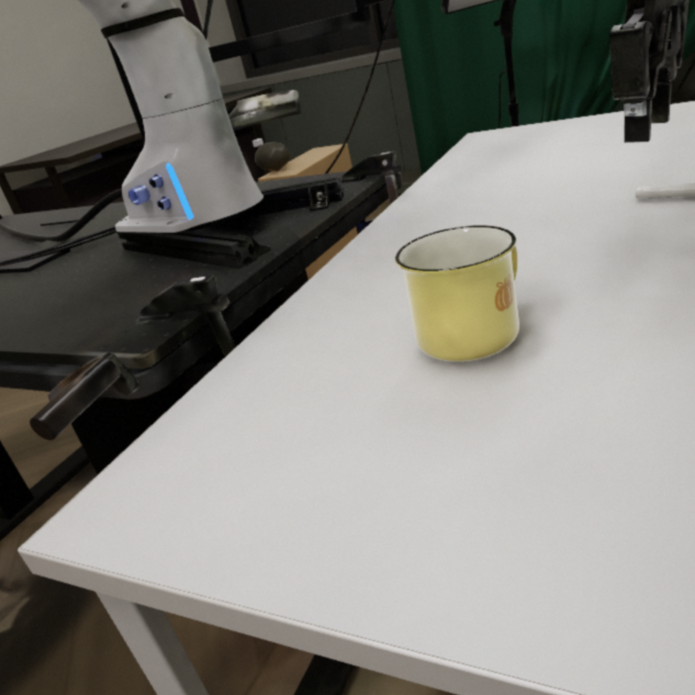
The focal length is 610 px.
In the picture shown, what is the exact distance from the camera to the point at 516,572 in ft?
1.025

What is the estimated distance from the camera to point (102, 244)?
100.9cm

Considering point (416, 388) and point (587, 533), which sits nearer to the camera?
point (587, 533)

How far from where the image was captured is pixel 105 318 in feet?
2.230

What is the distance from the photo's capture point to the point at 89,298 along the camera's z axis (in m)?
0.761

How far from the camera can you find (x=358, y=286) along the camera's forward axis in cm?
70.0

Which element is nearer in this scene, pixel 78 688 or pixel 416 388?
pixel 416 388

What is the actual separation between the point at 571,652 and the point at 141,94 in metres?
0.772

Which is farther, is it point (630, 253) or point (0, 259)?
point (0, 259)

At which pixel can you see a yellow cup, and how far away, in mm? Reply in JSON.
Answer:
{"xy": [447, 327], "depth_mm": 487}

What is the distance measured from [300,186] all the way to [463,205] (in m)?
0.250

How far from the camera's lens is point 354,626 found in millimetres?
306

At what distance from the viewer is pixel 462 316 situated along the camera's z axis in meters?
0.479

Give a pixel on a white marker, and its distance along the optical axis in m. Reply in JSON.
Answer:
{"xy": [675, 191], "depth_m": 0.715}

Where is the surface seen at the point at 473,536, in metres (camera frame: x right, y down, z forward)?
(0.070, 0.105, 0.340)

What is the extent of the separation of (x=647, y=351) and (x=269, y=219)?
0.605m

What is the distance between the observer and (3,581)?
1470 millimetres

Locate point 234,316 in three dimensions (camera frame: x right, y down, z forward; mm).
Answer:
(-125, -34, 677)

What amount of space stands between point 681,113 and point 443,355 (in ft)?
2.844
